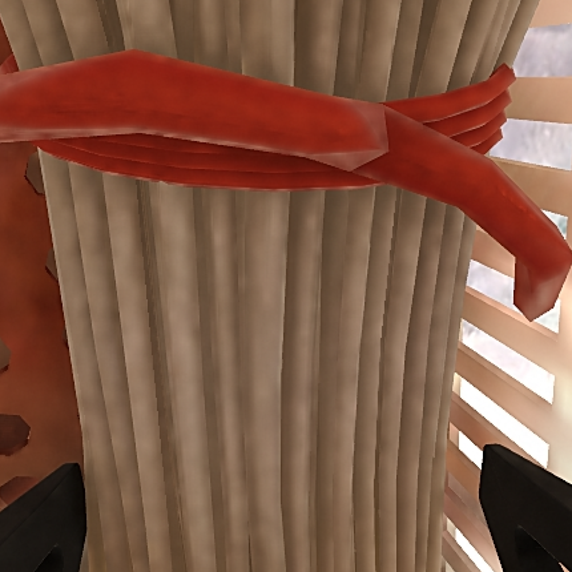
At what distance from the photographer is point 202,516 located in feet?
0.281

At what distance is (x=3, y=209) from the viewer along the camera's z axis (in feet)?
0.379

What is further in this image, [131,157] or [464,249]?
[464,249]

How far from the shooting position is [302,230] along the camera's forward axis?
6.5 cm

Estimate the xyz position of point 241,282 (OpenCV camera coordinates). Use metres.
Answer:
(-0.006, -0.001, 0.069)

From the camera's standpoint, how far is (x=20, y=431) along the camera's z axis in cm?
14.8

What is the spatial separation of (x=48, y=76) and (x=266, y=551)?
76mm

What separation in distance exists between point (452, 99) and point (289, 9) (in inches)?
0.87

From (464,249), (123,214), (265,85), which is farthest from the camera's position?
(464,249)

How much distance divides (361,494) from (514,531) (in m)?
0.029

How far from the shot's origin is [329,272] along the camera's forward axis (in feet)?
0.239

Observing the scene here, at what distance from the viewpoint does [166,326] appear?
2.78 inches

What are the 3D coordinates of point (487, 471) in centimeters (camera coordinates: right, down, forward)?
(3.8, 3.5, 11.2)

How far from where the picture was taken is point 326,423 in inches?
3.37

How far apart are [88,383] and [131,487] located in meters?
0.020

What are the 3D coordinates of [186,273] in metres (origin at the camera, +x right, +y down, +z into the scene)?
(-0.012, -0.002, 0.066)

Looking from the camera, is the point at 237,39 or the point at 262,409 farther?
the point at 262,409

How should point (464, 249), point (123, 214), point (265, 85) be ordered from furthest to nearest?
point (464, 249), point (123, 214), point (265, 85)

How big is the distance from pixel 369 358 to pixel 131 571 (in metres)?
0.065

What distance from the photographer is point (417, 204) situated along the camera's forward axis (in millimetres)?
69

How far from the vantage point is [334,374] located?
0.081m

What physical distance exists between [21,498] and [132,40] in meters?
0.079
